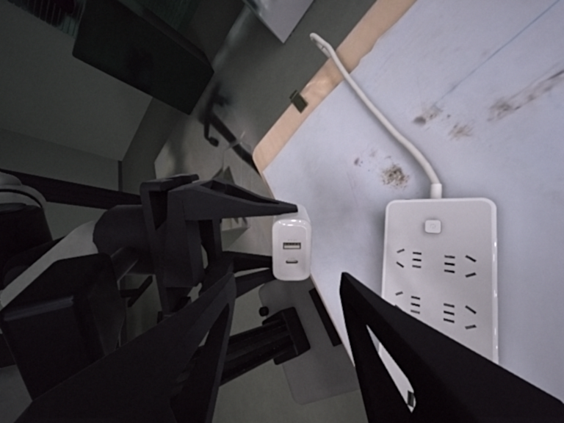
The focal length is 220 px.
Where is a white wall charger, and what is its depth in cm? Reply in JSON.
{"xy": [297, 234], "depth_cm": 14.8}
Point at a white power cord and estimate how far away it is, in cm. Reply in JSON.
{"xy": [324, 46], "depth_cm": 36.1}
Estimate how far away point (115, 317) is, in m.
0.105
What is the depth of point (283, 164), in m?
0.386
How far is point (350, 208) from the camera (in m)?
0.292
